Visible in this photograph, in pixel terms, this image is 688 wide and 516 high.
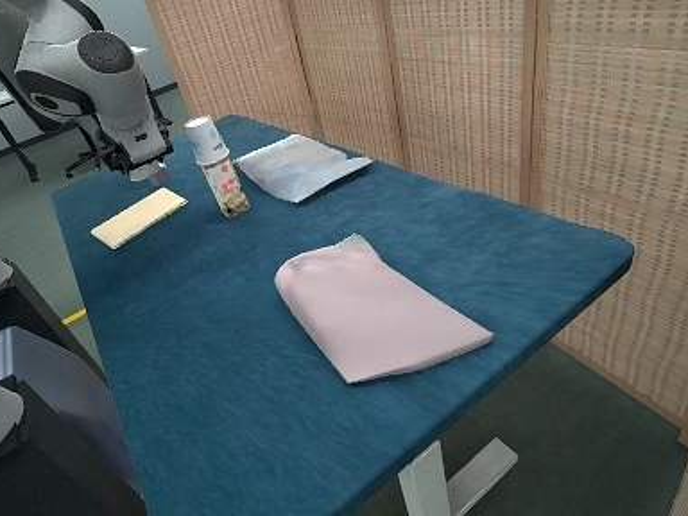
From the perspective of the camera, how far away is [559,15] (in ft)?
2.932

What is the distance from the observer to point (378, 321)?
1.868 ft

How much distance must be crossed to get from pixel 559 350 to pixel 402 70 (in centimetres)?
99.6

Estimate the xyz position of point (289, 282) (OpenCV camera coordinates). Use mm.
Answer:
(-82, 36, 645)

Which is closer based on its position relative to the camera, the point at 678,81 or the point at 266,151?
the point at 678,81

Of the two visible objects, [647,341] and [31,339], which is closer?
[31,339]

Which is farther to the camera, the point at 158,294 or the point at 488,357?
the point at 158,294

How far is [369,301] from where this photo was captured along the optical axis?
1.933ft

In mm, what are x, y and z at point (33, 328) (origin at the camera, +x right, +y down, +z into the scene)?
(-734, 167, 990)

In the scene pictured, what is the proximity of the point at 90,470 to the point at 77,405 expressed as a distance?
160 millimetres

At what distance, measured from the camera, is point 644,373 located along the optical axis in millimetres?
1138

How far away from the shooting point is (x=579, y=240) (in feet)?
2.205

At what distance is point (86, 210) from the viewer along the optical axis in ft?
3.878

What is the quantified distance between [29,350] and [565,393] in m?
1.368

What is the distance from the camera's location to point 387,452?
0.468 m

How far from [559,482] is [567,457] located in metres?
0.072

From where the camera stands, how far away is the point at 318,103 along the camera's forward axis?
5.991 feet
